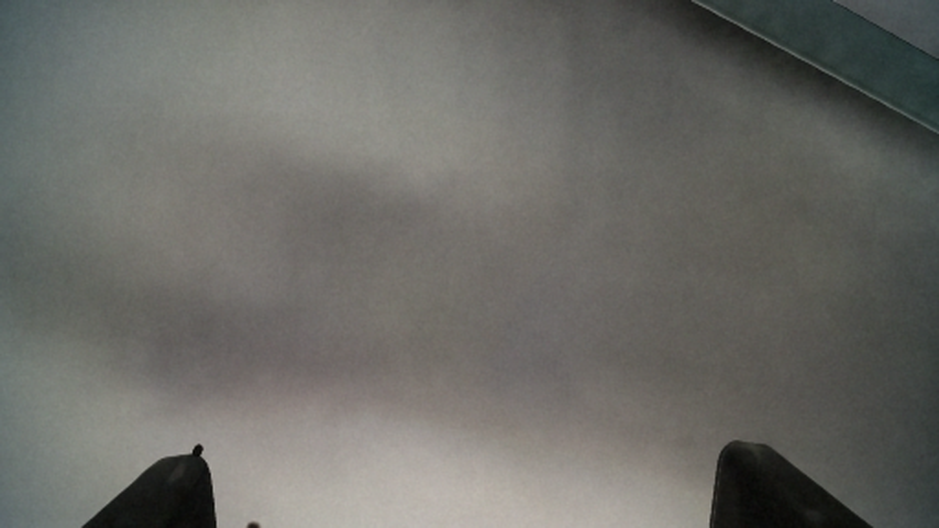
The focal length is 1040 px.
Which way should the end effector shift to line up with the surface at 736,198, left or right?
To grasp the surface at 736,198, the jaws have to slide right.
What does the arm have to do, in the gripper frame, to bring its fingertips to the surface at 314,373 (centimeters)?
Measured from the fingertips in the gripper's own frame, the surface at 314,373 lies 2.5 cm to the left, 1.2 cm down and 6.0 cm forward.
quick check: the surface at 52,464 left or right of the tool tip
Compared with the jaws, the surface at 52,464 is off to the left.
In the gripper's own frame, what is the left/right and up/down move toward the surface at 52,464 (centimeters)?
In the gripper's frame, pointing the fingers straight at the surface at 52,464 calls for a shift of 7.1 cm to the left and 2.7 cm down.
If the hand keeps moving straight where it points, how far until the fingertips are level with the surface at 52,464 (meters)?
Projected onto the approach axis, the distance from the fingertips to the surface at 52,464 comes to 0.055 m.
